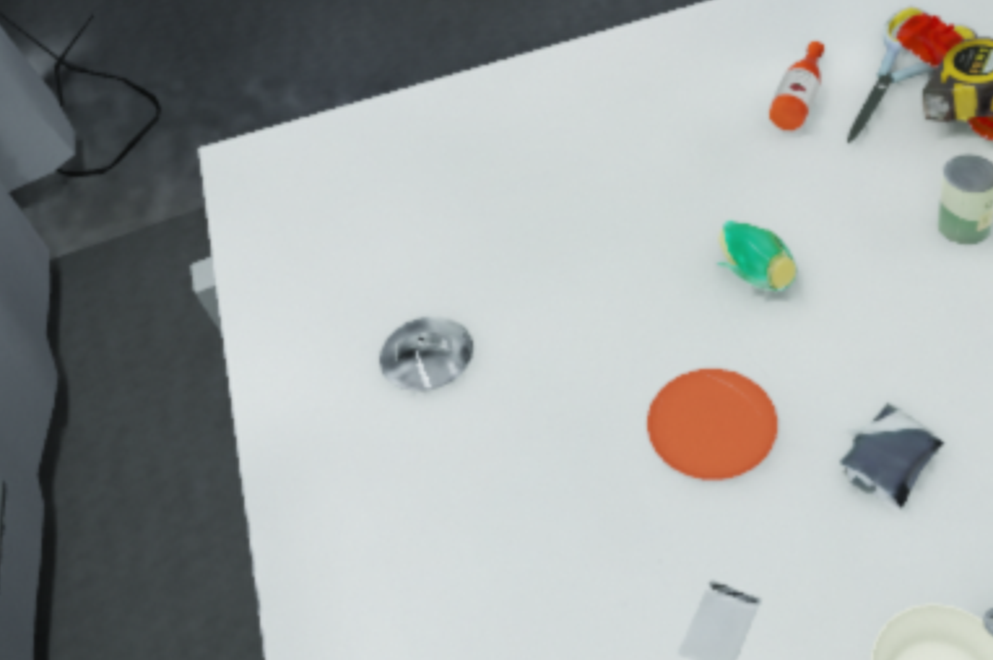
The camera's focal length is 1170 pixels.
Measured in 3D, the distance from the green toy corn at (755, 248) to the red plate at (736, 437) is 6.1 inches.
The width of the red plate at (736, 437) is 3.7 inches.
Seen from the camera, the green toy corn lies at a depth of 36.4 inches.
